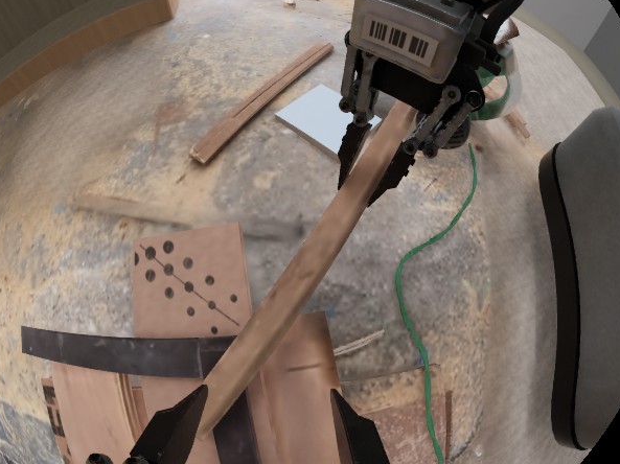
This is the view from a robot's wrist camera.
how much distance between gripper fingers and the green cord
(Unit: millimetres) ~274 mm
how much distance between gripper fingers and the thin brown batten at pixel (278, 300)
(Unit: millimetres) ~66 mm
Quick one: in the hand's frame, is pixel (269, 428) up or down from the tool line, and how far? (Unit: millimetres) 94 mm down
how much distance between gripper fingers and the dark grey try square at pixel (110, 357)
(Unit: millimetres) ~184 mm
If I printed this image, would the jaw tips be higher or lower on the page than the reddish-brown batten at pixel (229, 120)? lower
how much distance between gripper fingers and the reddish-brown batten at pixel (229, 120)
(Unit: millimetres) ~397 mm
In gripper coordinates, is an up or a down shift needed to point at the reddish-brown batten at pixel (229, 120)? up
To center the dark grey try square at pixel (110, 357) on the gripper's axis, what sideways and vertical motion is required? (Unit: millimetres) 161 mm left / 52 mm down
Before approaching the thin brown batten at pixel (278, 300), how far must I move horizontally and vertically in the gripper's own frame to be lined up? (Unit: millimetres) 3 mm right / 29 mm up
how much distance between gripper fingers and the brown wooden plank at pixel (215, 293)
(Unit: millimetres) ~122 mm
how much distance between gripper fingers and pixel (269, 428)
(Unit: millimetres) ~110 mm
